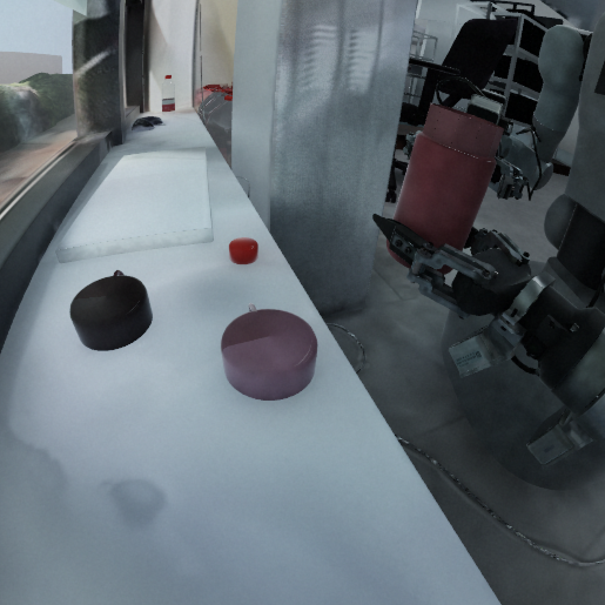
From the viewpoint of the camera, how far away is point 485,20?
1320 millimetres

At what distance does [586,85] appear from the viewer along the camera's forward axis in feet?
1.124

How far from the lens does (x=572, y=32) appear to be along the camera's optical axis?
36.5 centimetres

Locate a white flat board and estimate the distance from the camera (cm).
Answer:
[133, 197], 46.0 cm

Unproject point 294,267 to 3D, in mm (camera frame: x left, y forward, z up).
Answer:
(18, 764, 77)

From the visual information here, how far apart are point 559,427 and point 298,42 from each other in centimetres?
63.2

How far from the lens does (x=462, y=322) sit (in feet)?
2.093

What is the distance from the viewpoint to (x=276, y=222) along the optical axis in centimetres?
68.1

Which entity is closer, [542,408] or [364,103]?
[542,408]

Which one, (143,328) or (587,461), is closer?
(143,328)

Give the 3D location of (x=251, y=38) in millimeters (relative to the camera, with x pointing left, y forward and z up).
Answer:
(110, 561, 527)

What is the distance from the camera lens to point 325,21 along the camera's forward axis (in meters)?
0.468

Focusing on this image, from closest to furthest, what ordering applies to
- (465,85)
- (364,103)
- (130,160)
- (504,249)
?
(504,249) < (364,103) < (130,160) < (465,85)

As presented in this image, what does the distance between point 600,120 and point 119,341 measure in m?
0.650

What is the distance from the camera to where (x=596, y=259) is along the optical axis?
16.32 inches

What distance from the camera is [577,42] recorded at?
14.48 inches

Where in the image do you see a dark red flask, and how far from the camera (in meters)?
[452, 162], 0.218 meters

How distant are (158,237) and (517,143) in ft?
1.995

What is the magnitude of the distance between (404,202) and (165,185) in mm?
397
